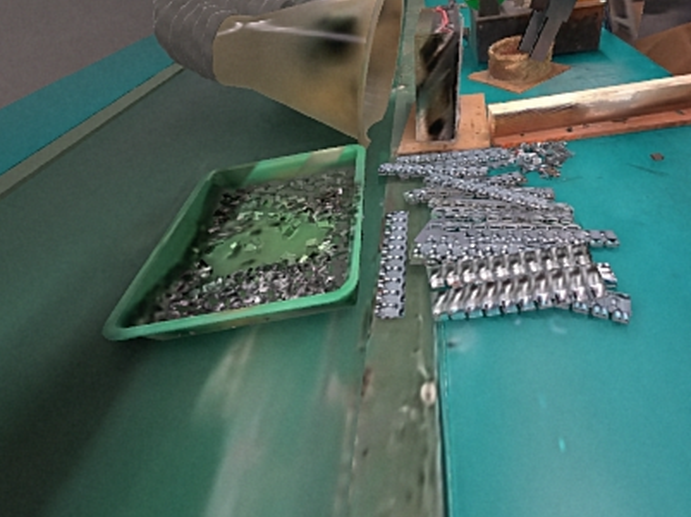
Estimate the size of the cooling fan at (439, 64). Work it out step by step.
Real span ≈ 14.6 cm
Opposite edges: (439, 5), (439, 140)
Apparent span = 140 − 5 = 135 px
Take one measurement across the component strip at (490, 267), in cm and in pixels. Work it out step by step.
Real span ≈ 11.1 cm
Opposite edges: (428, 277), (590, 252)
Apparent span = √((590 − 428)² + (277 − 252)²) = 164 px
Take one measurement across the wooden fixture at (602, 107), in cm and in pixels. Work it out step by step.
Real span ≈ 5.0 cm
Opposite edges: (600, 87), (606, 135)
Apparent span = √((606 − 600)² + (135 − 87)²) = 48 px
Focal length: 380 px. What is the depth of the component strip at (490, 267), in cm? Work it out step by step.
Depth = focal length × real span ÷ apparent span = 380 × 11.1 ÷ 164 = 25.7 cm
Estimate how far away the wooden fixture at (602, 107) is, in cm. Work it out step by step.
Depth = focal length × real span ÷ apparent span = 380 × 5.0 ÷ 48 = 39.6 cm
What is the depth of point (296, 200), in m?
0.376
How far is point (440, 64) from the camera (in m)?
0.359
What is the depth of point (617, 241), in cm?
26.6
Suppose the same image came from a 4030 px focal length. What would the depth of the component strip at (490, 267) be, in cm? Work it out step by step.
Depth = focal length × real span ÷ apparent span = 4030 × 11.1 ÷ 164 = 272.8 cm
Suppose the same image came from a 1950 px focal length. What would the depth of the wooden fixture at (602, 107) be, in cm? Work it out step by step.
Depth = focal length × real span ÷ apparent span = 1950 × 5.0 ÷ 48 = 203.1 cm
